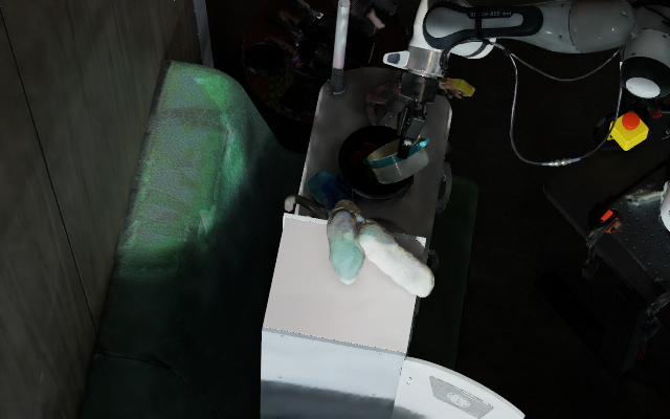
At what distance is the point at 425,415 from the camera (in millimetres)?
3937

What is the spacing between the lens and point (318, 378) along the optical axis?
394.6 cm

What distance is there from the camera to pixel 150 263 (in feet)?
14.163

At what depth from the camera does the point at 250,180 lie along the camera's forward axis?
15.233 ft

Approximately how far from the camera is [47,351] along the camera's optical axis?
378.8cm

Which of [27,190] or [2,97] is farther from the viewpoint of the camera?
[27,190]

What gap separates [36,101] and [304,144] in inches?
77.68

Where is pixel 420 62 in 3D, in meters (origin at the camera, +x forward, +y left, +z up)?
(4.059, -0.176, 0.303)

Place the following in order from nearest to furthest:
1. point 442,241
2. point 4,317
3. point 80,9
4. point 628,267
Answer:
point 4,317 → point 80,9 → point 628,267 → point 442,241

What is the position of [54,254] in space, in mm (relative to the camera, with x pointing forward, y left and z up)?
(3737, 531, -84)

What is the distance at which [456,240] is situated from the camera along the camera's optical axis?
476.0cm

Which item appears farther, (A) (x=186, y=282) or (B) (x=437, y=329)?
(B) (x=437, y=329)

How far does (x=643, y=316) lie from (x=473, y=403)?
1029mm

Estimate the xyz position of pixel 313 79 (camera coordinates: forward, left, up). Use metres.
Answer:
(4.979, 0.054, 0.329)

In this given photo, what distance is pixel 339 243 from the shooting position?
3784 millimetres

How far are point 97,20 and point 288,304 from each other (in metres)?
0.665

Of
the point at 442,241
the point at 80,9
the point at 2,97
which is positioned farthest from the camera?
the point at 442,241

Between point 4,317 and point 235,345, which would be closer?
point 4,317

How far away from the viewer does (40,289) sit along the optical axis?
143.89 inches

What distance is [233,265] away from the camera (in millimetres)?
4544

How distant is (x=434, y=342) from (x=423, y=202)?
45.0 cm

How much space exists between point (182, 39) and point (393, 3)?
594mm

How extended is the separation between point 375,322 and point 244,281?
0.859m
